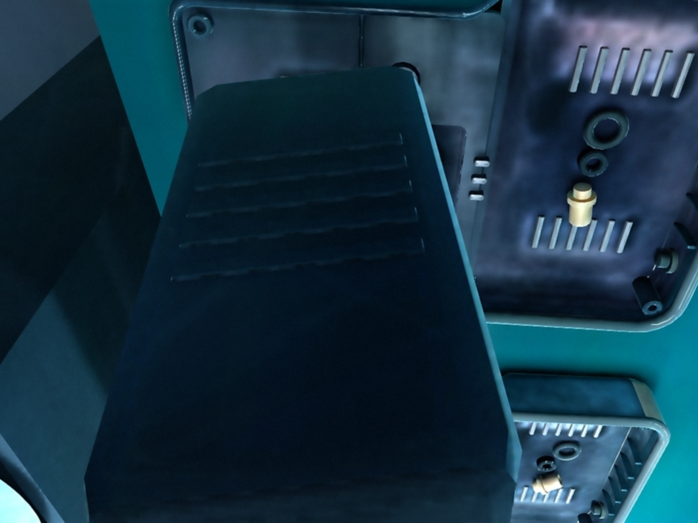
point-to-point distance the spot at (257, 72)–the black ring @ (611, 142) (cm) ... 9.2
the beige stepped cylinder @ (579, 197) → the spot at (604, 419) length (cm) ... 9.0
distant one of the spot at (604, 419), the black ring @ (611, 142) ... spot at (604, 419)
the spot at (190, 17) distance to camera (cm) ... 13.4
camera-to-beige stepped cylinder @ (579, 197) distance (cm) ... 16.5
